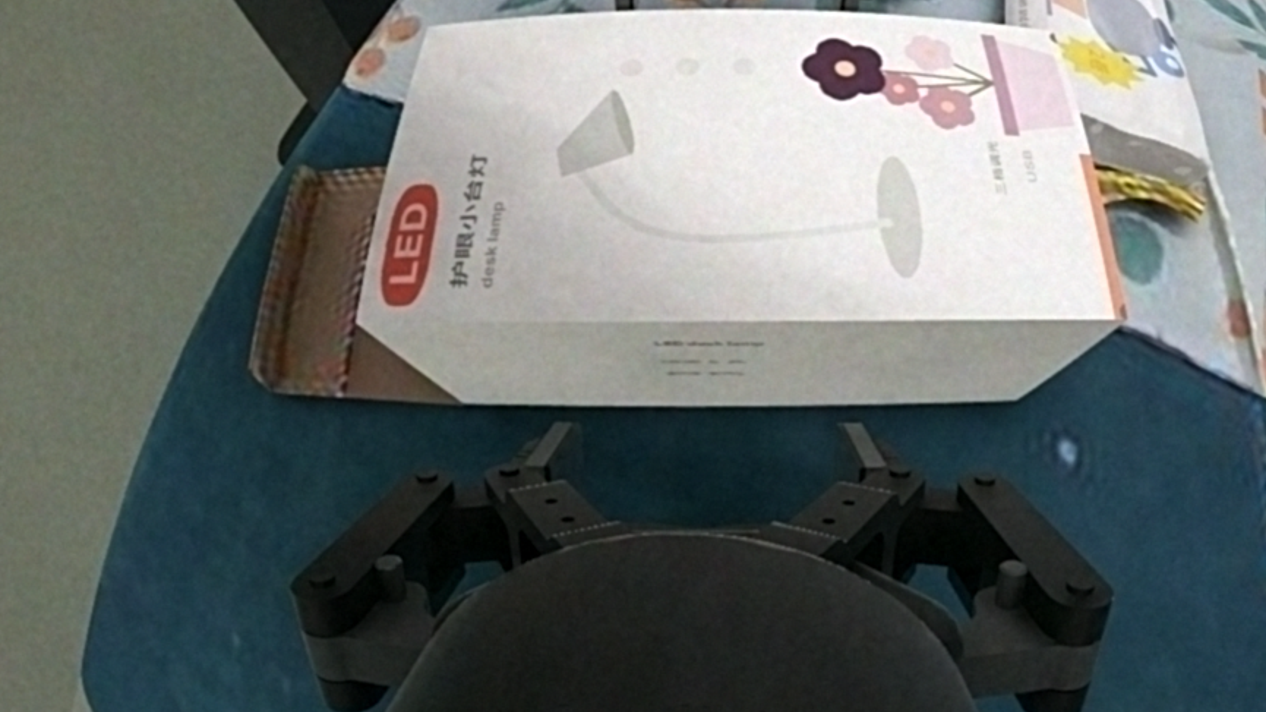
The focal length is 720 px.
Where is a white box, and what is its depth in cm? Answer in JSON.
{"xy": [908, 179], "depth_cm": 18.1}
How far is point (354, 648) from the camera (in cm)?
10.0
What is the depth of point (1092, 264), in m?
0.17
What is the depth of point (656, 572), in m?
0.07
